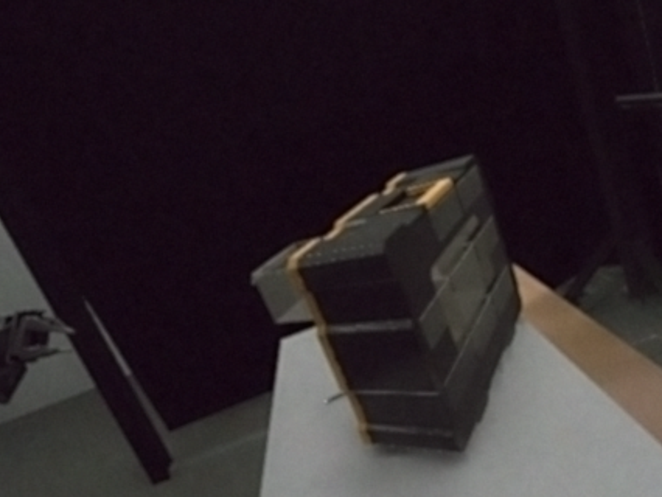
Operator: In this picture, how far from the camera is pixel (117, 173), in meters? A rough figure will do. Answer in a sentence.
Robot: Its depth is about 1.9 metres.
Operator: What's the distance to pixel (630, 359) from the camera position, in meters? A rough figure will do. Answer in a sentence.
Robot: It's about 0.7 metres away.
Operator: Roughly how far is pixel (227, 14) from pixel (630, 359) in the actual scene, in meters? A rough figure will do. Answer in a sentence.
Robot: They're about 1.6 metres apart.
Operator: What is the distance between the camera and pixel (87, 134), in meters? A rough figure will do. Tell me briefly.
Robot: Close to 1.8 metres.
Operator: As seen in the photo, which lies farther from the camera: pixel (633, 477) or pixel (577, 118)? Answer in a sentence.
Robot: Pixel (577, 118) is further away.
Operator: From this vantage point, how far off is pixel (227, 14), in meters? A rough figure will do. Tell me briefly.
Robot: Maybe 1.7 metres.
